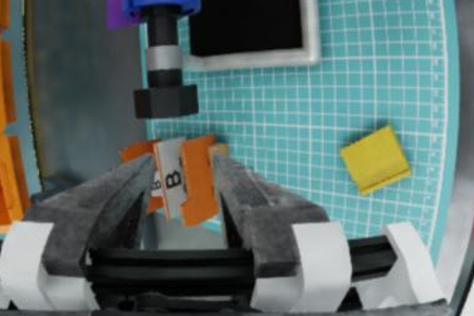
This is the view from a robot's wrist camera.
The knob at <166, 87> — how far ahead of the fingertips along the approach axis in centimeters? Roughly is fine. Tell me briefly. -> Depth-wise, along the approach, the knob at <166, 87> lies in front of the fingers by 3cm.
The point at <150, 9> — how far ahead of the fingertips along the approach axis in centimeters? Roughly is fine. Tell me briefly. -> Depth-wise, along the approach, the point at <150, 9> lies in front of the fingers by 6cm.
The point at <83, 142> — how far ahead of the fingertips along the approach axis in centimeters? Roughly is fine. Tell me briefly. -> Depth-wise, along the approach, the point at <83, 142> lies in front of the fingers by 27cm.
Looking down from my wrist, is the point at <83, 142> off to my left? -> yes
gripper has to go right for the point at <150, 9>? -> no
